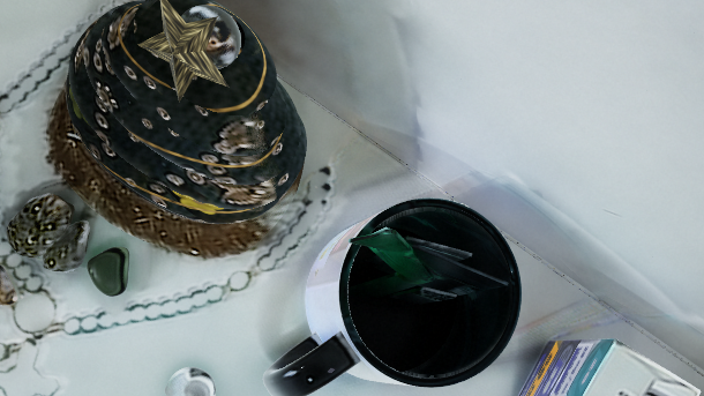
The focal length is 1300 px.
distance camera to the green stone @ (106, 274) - 0.622 meters
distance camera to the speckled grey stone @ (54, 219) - 0.616 meters
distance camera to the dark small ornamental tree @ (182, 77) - 0.441 meters
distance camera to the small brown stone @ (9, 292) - 0.618 meters
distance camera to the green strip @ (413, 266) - 0.582 meters
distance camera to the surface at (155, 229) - 0.635 meters
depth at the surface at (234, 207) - 0.592 meters
